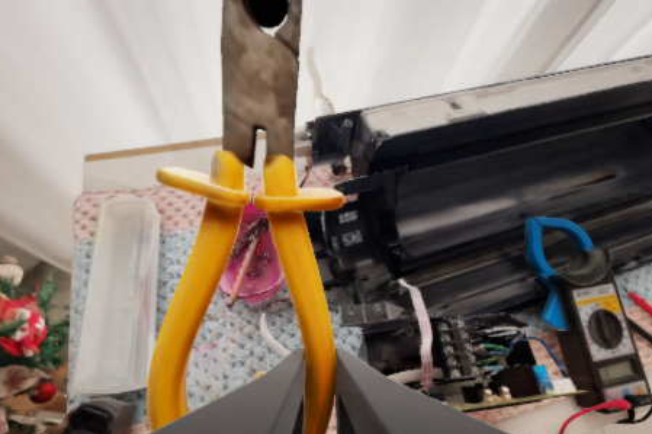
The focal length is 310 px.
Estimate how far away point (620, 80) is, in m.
0.334
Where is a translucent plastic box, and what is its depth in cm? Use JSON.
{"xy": [113, 270], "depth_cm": 32.7}
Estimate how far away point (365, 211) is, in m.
0.379
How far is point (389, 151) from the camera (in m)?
0.292
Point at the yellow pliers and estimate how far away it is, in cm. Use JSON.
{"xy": [272, 60], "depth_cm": 6.9}
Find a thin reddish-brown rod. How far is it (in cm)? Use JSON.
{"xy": [233, 301], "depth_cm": 30.0}
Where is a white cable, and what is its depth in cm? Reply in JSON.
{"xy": [266, 334], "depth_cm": 28.3}
